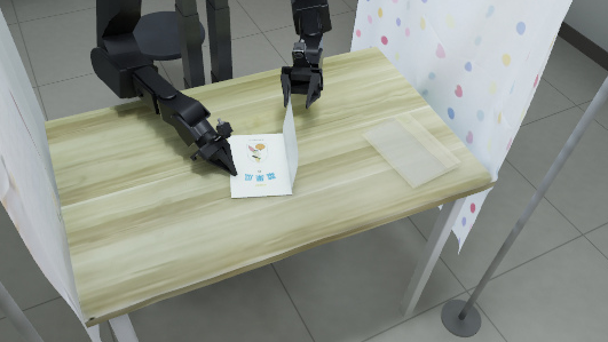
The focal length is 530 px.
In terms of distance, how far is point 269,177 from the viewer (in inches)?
49.61

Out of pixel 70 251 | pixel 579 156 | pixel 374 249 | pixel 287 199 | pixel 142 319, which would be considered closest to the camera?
pixel 70 251

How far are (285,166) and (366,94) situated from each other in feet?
1.215

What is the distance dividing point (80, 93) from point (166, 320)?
4.311 ft

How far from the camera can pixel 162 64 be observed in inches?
107.16

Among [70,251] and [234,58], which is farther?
[234,58]

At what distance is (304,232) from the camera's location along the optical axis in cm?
116.5

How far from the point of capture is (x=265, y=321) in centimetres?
180.6

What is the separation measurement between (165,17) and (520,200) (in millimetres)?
1678

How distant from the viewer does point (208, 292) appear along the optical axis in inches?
73.50

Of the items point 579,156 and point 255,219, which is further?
point 579,156

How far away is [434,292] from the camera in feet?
6.332

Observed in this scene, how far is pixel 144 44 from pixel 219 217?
3.790 ft

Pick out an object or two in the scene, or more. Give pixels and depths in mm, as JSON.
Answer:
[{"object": "translucent plastic sheet", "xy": [409, 146], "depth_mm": 1347}]

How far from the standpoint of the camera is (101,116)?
4.503ft

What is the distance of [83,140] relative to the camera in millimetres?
1310

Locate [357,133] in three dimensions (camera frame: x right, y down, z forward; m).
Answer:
(0.141, -0.099, 1.391)

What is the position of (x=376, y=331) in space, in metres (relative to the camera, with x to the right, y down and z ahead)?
(0.248, 0.553, 1.811)
